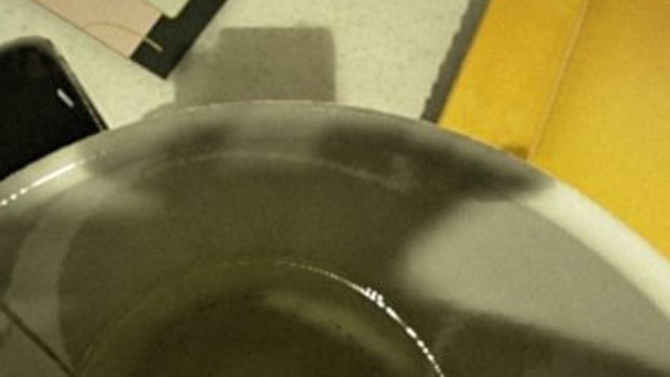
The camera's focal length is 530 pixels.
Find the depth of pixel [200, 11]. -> 200 mm
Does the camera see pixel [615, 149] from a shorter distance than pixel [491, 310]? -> no
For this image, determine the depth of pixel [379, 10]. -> 216 mm
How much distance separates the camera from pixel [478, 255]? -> 68 mm
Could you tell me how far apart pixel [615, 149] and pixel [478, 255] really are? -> 168 mm
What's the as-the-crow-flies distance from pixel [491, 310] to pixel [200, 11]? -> 167 mm
